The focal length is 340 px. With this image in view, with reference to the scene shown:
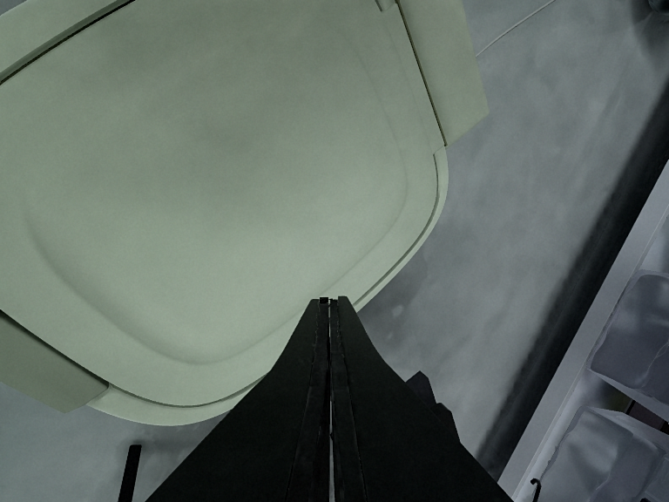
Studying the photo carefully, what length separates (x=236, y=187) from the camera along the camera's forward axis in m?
0.16

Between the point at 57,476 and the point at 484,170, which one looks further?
the point at 484,170

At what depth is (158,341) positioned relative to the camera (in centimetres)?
16.9

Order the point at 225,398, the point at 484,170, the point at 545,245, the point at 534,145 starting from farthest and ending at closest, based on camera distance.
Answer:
the point at 545,245
the point at 534,145
the point at 484,170
the point at 225,398

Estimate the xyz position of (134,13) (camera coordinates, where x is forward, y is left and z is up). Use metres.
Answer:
(0.133, 0.079, 0.094)

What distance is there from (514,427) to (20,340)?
1565mm

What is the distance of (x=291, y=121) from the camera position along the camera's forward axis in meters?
0.17

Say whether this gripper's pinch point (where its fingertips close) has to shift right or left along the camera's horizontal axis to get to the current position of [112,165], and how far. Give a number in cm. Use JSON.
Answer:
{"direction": "left", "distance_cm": 9.0}

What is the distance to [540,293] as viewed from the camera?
111.3cm

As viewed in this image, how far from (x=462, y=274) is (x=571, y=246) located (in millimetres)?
502

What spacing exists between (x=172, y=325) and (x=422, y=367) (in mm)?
881

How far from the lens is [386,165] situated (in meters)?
0.20

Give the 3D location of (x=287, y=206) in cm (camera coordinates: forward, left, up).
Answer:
(17.9, 2.5, 2.3)

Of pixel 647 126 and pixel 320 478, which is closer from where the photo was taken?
pixel 320 478

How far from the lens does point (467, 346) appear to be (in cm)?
100.6

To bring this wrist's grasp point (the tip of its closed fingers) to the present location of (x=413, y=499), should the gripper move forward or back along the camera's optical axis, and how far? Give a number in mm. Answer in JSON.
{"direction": "back", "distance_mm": 64}

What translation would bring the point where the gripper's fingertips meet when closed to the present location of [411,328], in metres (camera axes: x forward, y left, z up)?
(0.768, -0.200, -0.180)

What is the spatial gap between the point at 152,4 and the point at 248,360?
0.18m

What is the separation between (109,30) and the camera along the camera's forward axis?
131 mm

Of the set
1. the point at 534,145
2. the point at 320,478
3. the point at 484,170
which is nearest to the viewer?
the point at 320,478

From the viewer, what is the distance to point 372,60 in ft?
0.60

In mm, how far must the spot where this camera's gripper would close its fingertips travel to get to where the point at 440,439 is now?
58

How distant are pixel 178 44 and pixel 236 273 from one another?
4.15 inches

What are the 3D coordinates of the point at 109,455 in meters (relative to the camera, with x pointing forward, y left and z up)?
(0.596, 0.398, -0.361)

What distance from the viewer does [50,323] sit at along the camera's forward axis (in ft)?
0.49

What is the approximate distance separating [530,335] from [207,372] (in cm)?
124.7

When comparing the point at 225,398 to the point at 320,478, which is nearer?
the point at 320,478
